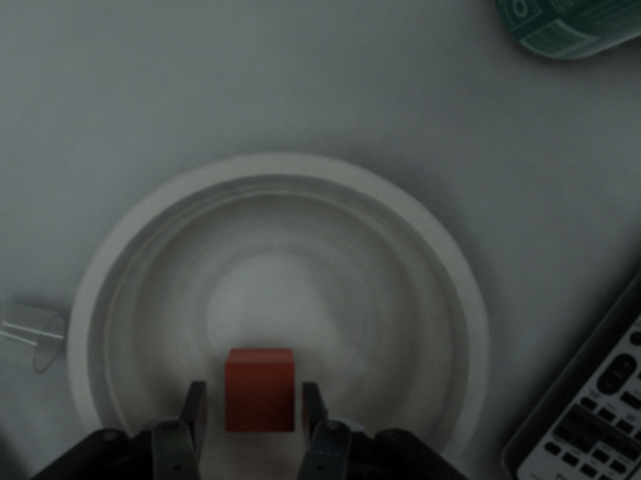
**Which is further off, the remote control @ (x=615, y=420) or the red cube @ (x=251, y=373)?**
remote control

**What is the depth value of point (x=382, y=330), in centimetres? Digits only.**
23.1

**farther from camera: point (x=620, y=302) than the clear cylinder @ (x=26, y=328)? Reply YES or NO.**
YES.

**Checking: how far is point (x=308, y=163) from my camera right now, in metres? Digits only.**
0.169

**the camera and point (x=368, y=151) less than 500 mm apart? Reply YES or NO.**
YES.

